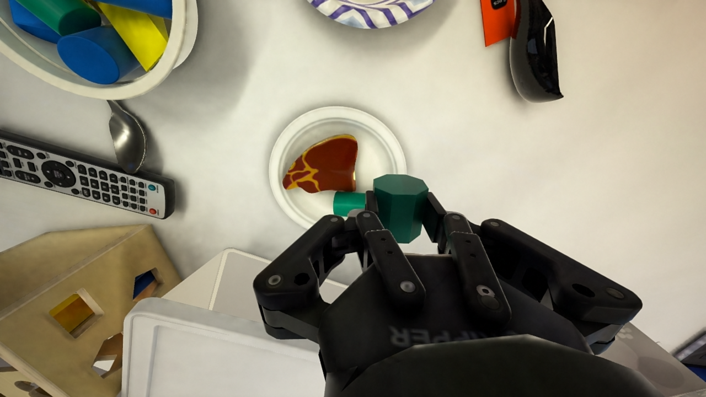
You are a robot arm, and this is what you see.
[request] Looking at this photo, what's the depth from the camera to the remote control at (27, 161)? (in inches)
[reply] 8.7 in
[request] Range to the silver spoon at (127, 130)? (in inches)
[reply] 8.9 in
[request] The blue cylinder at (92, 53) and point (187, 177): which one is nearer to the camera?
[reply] the blue cylinder at (92, 53)
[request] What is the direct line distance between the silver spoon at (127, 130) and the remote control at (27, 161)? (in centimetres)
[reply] 10.1 cm
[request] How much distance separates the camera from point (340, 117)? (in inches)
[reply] 8.3 in
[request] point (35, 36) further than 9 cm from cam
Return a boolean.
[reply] true
